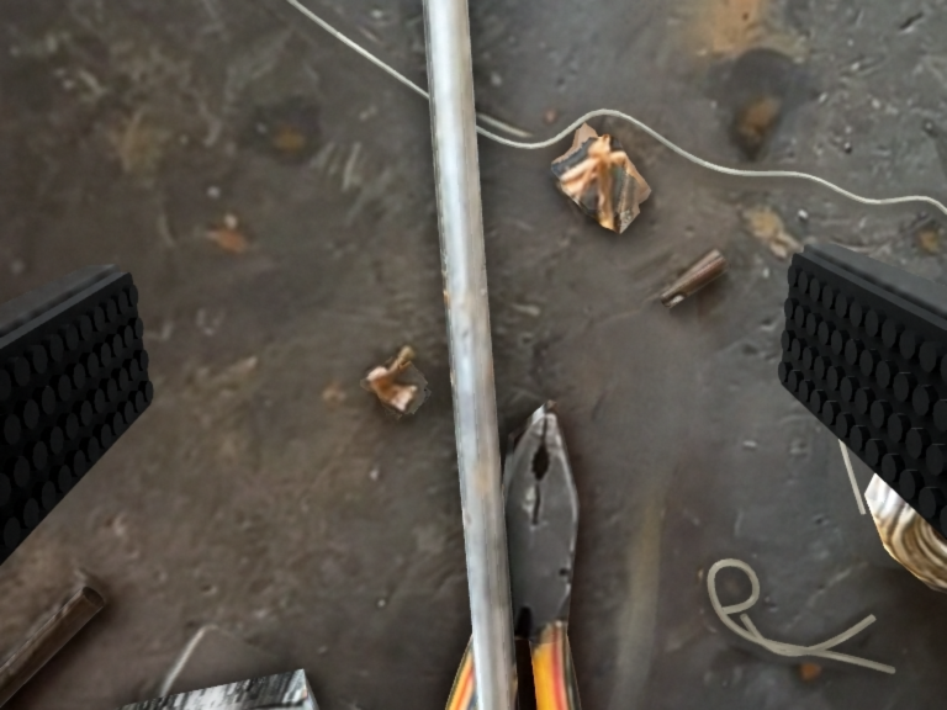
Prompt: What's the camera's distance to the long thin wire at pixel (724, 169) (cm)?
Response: 29.3

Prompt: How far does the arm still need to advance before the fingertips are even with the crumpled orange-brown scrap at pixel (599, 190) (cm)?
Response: 14.9

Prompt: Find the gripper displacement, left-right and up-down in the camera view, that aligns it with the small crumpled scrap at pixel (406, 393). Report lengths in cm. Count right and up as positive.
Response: (-1.8, -6.4)

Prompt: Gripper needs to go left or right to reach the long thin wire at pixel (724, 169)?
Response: right

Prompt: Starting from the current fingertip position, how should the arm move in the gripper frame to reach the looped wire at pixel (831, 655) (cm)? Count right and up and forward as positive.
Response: (14.0, -17.2, 12.4)

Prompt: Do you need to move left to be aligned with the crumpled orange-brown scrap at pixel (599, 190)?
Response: No.

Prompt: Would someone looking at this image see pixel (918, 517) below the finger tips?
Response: Yes.

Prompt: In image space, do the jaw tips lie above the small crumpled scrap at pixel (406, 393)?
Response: Yes.

